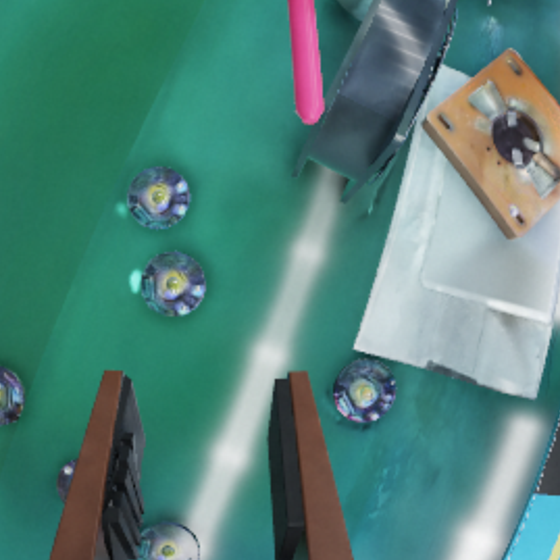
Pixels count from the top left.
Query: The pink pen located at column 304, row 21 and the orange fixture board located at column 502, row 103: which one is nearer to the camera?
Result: The pink pen.
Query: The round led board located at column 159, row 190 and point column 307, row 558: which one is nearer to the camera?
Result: Point column 307, row 558.
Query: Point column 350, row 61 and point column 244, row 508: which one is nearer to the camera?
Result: Point column 350, row 61.
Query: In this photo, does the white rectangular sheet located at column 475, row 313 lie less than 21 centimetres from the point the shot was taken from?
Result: Nope.
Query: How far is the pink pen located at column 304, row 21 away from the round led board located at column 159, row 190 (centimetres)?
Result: Around 19.9 centimetres.
